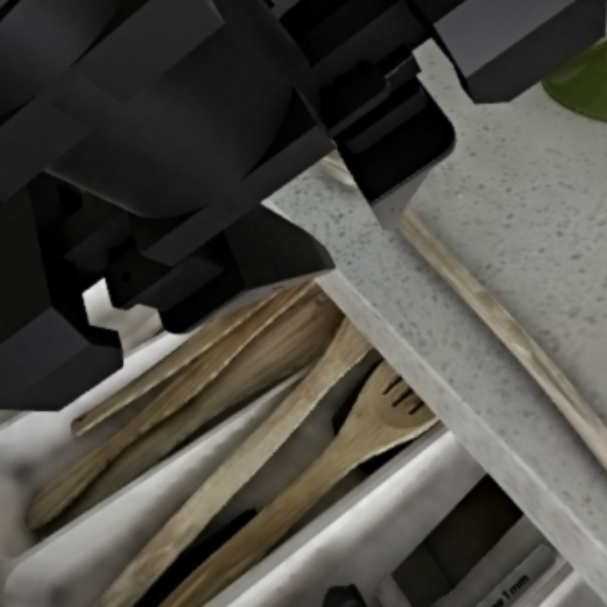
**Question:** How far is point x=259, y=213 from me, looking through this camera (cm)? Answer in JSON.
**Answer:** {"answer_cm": 18.4}

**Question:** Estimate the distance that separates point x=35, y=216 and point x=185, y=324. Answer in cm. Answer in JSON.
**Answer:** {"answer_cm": 4.9}

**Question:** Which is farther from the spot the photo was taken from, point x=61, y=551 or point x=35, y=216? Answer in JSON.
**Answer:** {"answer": "point x=61, y=551"}

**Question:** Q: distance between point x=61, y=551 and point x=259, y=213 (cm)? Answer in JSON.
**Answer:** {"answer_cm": 27.4}

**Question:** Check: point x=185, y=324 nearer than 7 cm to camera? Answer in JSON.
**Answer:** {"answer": false}

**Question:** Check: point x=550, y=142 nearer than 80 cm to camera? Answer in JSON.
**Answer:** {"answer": true}

